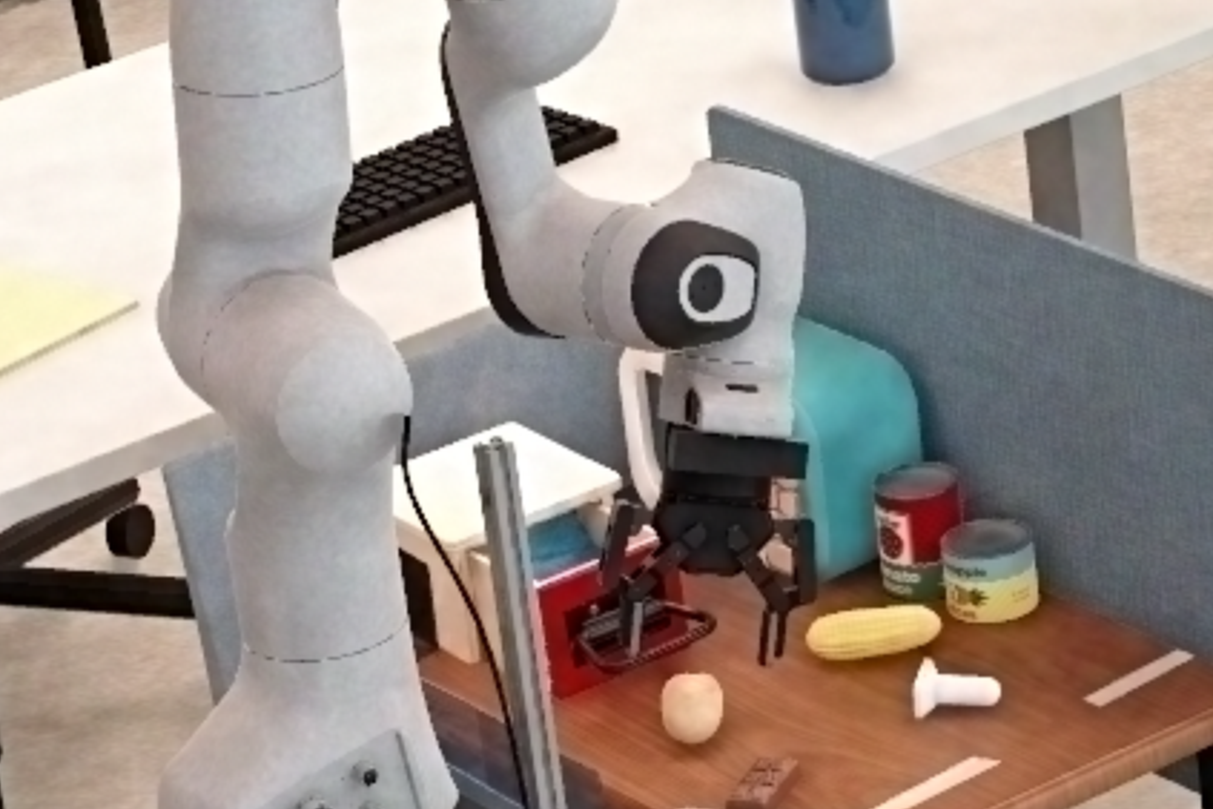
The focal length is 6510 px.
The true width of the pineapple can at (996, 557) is 0.2 feet.
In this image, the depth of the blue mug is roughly 17.6 feet.
